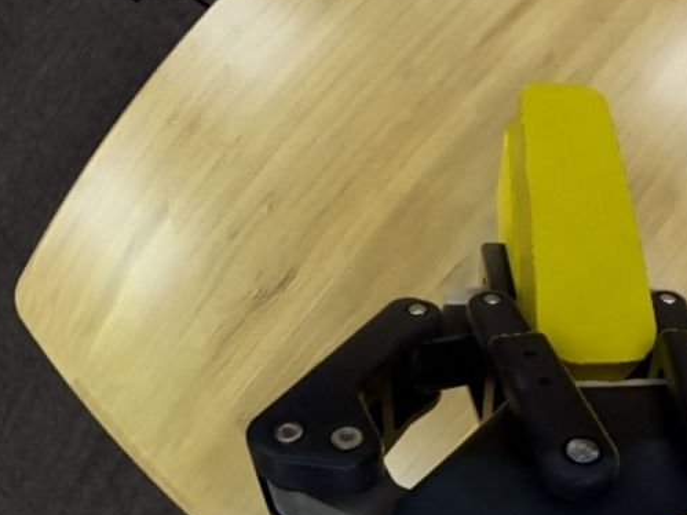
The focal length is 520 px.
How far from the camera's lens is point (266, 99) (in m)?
0.251

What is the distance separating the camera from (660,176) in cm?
20.9

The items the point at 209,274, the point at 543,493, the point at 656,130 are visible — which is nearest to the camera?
the point at 543,493

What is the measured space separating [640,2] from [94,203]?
31.7cm

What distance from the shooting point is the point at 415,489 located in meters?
0.076

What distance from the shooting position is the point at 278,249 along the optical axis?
0.822ft

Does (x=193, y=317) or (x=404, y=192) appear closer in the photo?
(x=404, y=192)

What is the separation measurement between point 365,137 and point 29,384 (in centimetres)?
141.9

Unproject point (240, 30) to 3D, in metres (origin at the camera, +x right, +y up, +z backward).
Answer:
(-0.060, 0.118, -0.255)

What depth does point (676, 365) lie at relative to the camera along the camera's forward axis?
3.24 inches

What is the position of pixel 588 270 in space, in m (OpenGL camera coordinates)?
(0.056, -0.004, -0.110)

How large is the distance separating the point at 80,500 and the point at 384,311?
1.504 meters

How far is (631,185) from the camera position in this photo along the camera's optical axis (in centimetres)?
21.2

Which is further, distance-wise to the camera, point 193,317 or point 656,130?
point 193,317

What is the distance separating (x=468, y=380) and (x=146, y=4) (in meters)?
1.343

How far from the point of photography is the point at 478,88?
0.748 ft

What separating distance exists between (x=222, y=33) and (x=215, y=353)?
166 mm

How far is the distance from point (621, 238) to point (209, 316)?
203 mm

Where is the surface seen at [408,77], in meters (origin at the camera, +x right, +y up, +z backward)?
(0.029, 0.086, -0.235)

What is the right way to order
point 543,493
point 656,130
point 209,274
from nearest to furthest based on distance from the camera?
point 543,493, point 656,130, point 209,274

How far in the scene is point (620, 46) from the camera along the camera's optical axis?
21.2cm

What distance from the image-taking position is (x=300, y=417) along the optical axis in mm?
88
